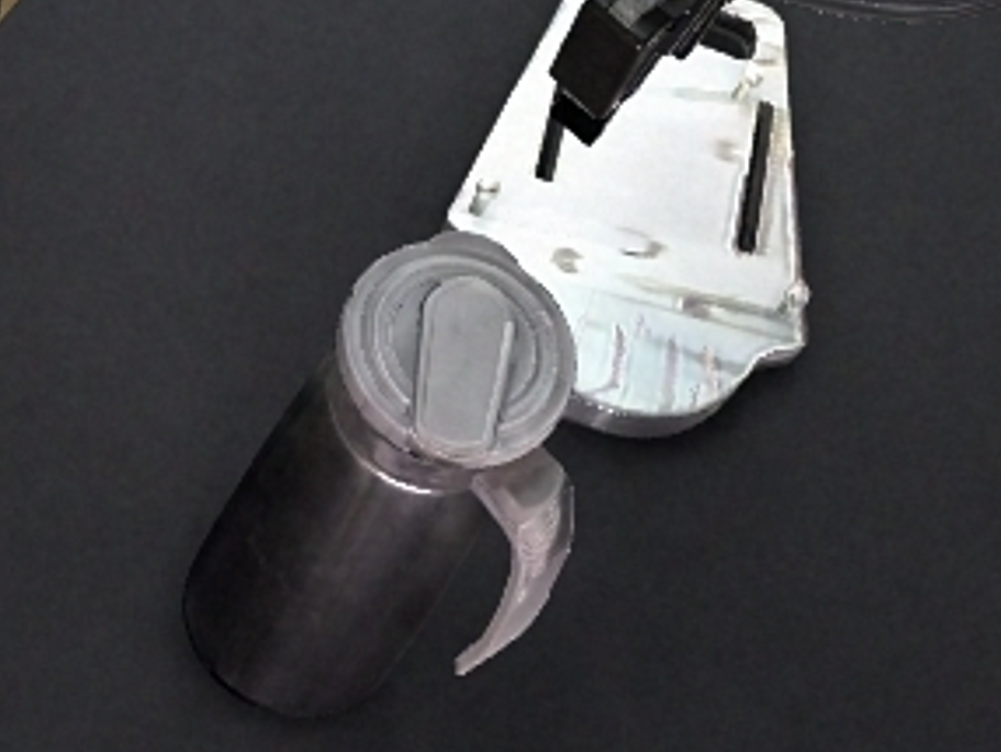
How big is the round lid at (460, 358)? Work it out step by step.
Physical size ≈ 8.7 cm
Endpoints: (371, 269), (542, 440)
Apparent size = √((542 - 371)² + (440 - 269)²) = 242 px
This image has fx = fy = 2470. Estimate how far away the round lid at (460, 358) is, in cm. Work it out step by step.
Distance = focal length · physical size / apparent size = 2470 · 8.7 / 242 = 88.8 cm
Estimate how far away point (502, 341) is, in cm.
88.1
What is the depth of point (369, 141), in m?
1.21
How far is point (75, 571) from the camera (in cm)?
102.2
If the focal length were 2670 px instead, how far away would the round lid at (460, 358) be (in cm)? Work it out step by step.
Distance = focal length · physical size / apparent size = 2670 · 8.7 / 242 = 96.0 cm
